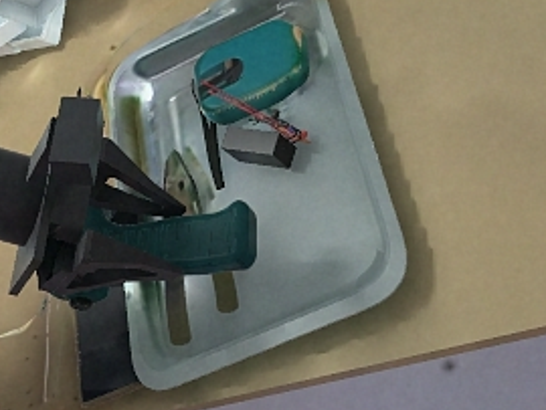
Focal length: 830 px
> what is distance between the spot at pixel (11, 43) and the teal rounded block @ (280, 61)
Around 0.319 m.
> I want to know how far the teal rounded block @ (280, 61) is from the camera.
Around 0.642 m.
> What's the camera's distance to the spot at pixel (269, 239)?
Around 0.615 m.
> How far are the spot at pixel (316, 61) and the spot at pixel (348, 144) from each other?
Around 0.080 m.
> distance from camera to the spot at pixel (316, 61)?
Around 0.649 m.
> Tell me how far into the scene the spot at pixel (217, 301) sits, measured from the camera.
Around 0.599 m.
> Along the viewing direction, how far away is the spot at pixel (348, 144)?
Around 0.611 m.
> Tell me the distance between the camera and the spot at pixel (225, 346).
Around 0.587 m.
